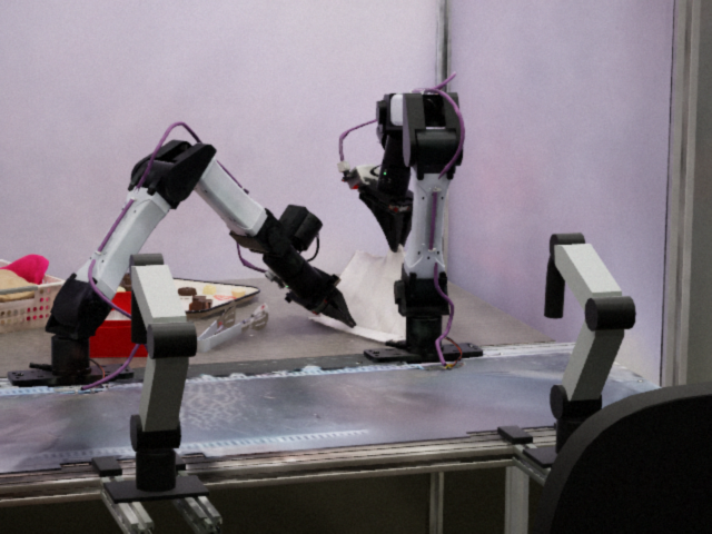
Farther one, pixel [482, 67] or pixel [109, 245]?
pixel [482, 67]
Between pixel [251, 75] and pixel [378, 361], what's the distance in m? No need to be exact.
0.9 metres
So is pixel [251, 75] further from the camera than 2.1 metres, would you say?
yes
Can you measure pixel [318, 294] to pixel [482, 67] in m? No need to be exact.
0.7 metres
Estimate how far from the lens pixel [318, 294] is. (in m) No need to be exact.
3.8 metres
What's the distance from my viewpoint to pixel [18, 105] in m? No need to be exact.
4.2 metres
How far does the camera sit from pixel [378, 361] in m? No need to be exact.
3.6 metres
